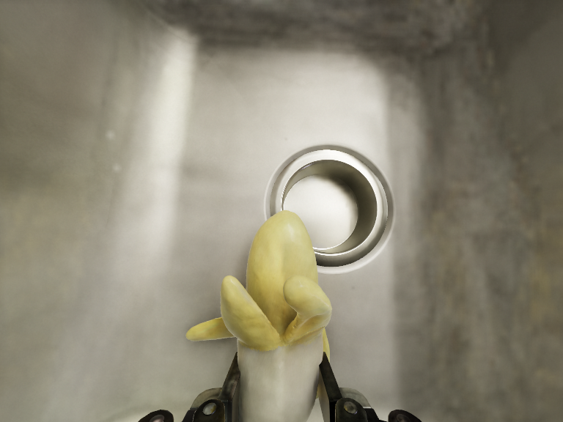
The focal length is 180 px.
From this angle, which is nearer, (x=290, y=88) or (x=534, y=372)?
(x=534, y=372)

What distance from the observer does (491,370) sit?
0.133 metres

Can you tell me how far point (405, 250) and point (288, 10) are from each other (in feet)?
0.847

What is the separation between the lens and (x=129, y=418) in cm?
13.6

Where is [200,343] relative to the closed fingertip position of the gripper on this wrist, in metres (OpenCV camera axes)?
(-0.066, 0.007, 0.030)

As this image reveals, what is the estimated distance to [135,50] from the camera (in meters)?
0.154

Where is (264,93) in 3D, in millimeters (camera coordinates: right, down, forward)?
(-17, -119, 186)

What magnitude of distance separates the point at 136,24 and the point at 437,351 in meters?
0.369

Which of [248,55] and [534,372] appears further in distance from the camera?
[248,55]

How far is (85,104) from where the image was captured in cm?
11.9

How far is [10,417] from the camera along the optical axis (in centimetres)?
9.1

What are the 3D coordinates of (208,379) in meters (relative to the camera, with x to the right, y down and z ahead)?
(-0.058, 0.134, 0.147)

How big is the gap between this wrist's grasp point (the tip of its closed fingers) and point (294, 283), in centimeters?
8.9

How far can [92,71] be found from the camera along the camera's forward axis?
12.2 cm

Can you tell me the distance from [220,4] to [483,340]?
369 millimetres

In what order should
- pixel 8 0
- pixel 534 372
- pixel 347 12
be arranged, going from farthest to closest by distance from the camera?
pixel 347 12
pixel 534 372
pixel 8 0

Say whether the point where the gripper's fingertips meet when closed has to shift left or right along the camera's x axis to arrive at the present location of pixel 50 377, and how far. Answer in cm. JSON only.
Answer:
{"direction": "left", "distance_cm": 13.4}

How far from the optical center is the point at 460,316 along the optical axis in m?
0.147

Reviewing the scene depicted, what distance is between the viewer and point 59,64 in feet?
0.339

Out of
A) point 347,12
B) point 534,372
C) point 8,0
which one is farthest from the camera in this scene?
point 347,12

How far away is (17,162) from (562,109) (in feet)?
0.963

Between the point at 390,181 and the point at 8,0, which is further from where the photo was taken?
the point at 390,181

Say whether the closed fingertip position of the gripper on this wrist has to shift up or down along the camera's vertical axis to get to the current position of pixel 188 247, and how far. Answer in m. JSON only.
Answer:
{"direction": "up", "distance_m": 0.070}

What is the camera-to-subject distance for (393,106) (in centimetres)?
18.8

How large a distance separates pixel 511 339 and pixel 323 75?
0.861 feet

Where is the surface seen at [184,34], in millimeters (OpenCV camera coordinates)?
(-98, -178, 186)

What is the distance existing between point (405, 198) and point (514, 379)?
14.0cm
